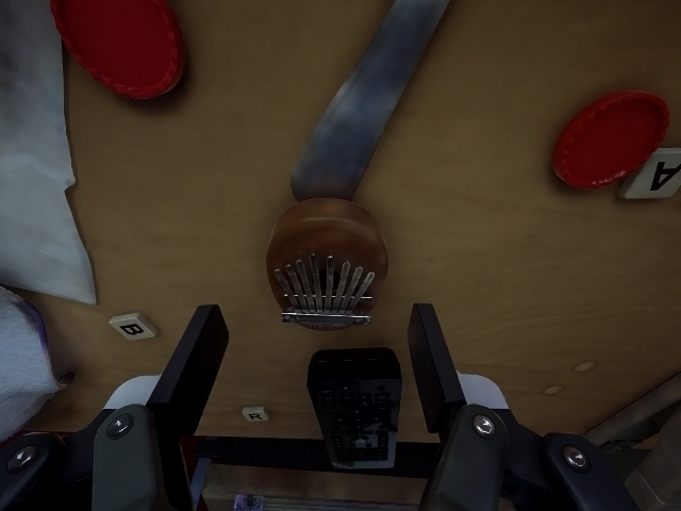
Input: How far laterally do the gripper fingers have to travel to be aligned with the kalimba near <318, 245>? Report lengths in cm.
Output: right by 0.1 cm
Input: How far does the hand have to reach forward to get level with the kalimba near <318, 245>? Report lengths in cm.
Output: 0.5 cm
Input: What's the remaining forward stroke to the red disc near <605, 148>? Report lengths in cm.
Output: 1.9 cm
